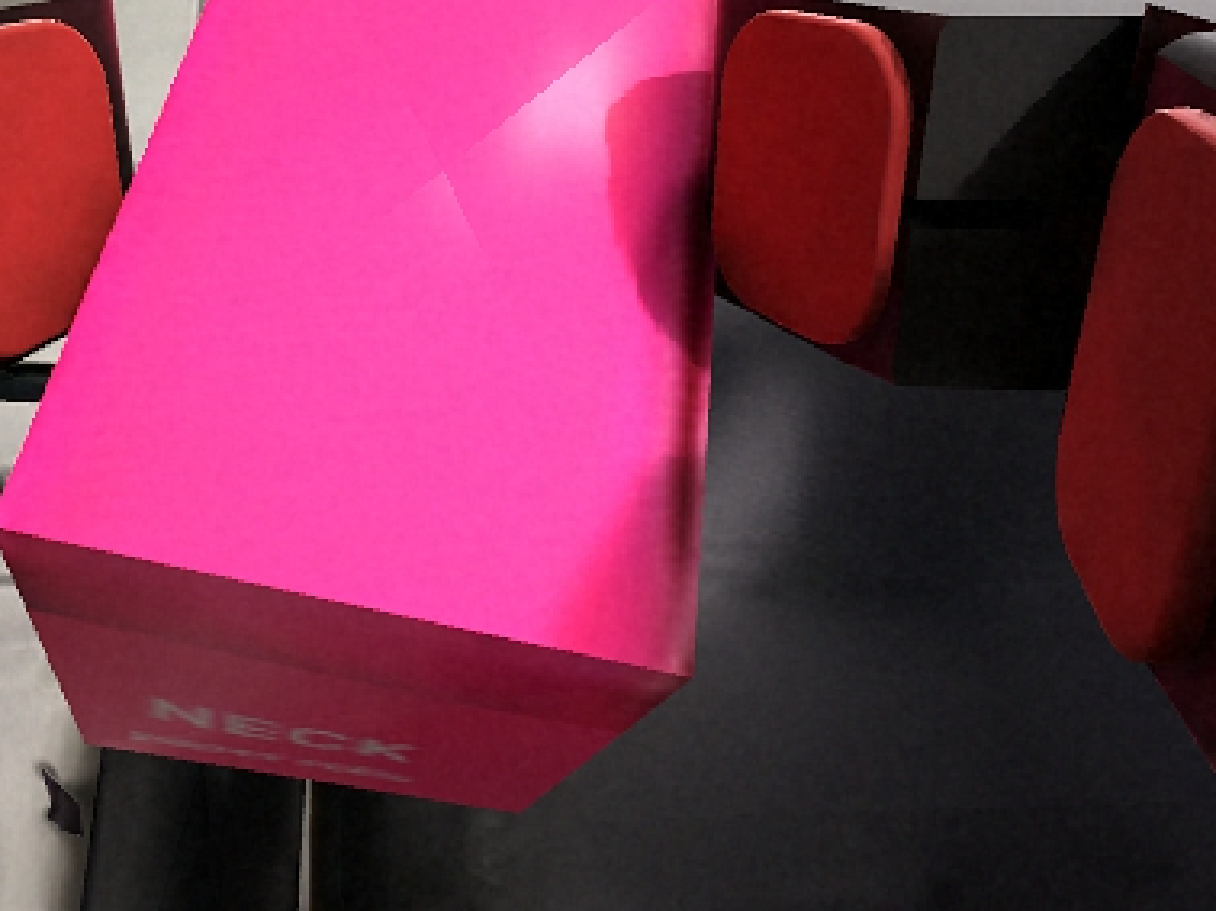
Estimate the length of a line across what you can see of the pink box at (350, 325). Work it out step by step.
True span ≈ 7.2 cm
Edge pixels: (90, 284), (710, 383)
Apparent span = √((710 − 90)² + (383 − 284)²) = 628 px
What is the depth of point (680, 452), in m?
0.14
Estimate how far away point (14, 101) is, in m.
0.13
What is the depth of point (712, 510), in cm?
33.5
